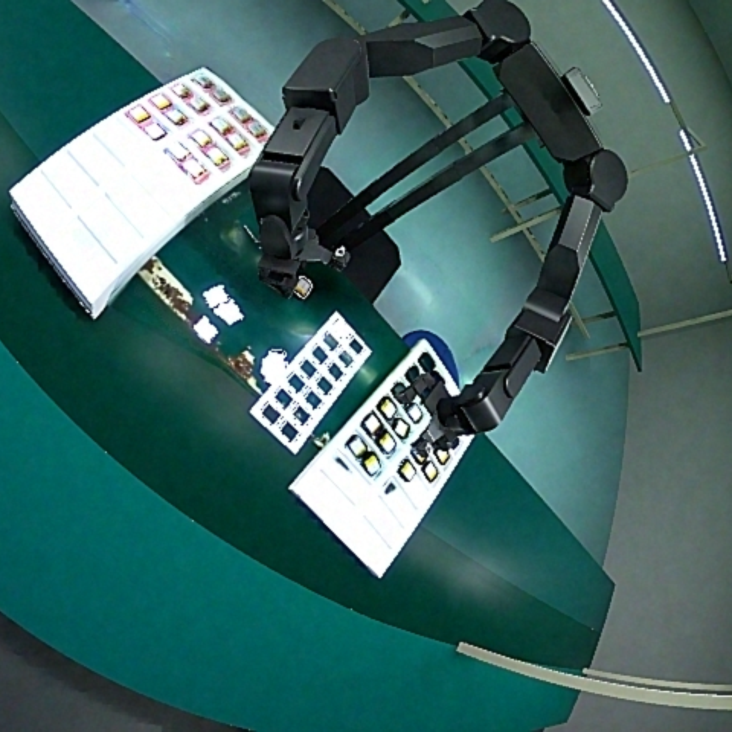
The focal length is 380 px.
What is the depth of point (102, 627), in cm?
37.4
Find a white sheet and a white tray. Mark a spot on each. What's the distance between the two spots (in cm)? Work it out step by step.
White sheet: at (342, 331), depth ~ 77.8 cm
White tray: at (388, 514), depth ~ 76.6 cm
Offset in the image plane ~ 40.3 cm
Depth offset = 77.8 - 76.6 = 1.2 cm
Total distance = sqrt(offset in the image plane**2 + depth offset**2) = sqrt(40.3**2 + 1.2**2) = 40.3 cm
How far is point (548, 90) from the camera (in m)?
0.555
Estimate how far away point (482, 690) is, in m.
0.875
